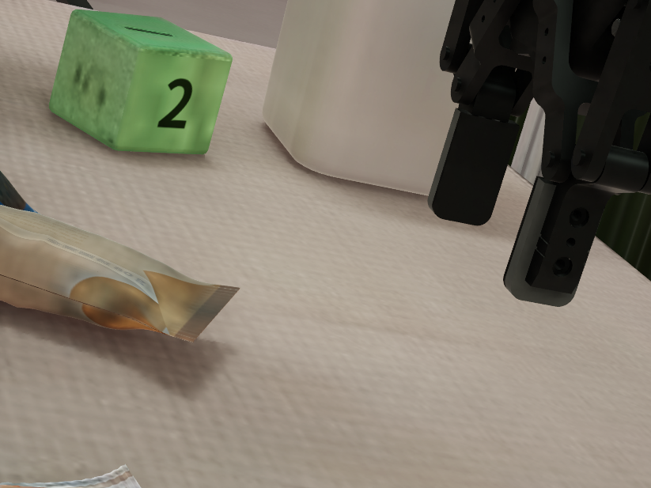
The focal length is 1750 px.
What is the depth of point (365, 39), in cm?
107.1
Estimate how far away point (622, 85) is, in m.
0.488
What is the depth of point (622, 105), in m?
0.490
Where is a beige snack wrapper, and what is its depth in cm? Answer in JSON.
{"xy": [47, 281], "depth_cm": 72.5}
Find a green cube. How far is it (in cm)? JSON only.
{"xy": [96, 89], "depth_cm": 102.5}
